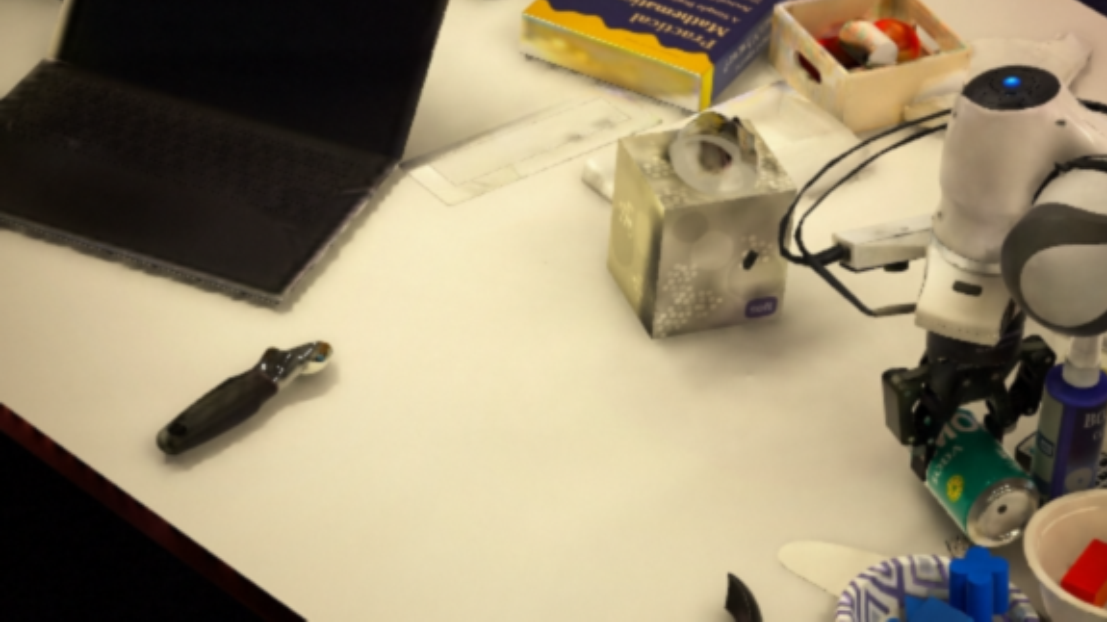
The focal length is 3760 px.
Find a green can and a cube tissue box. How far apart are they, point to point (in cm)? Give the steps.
Green can: at (992, 505), depth: about 285.1 cm
Cube tissue box: at (694, 259), depth: about 303.5 cm
Gap in the image plane: about 29.1 cm
Depth gap = 303.5 - 285.1 = 18.4 cm
Total distance = sqrt(gap in the image plane^2 + depth gap^2) = sqrt(29.1^2 + 18.4^2) = 34.4 cm
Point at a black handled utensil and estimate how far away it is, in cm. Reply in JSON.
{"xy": [220, 407], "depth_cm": 291.7}
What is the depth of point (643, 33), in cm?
336.6
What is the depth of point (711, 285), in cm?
305.8
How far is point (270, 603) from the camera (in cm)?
278.6
